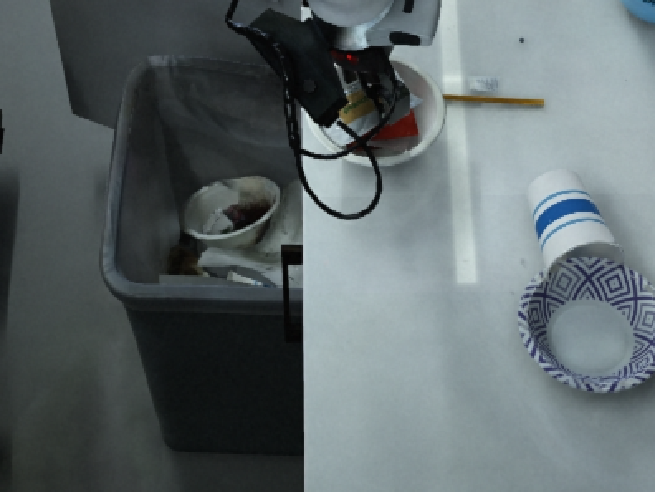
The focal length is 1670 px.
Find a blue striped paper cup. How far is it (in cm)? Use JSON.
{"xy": [553, 201], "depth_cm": 179.3}
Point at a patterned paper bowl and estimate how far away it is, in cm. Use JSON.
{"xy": [617, 320], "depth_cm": 179.1}
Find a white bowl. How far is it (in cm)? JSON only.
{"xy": [235, 201], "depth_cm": 253.1}
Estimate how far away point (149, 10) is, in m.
2.507
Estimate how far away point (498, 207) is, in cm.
186.6
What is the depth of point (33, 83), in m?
2.996
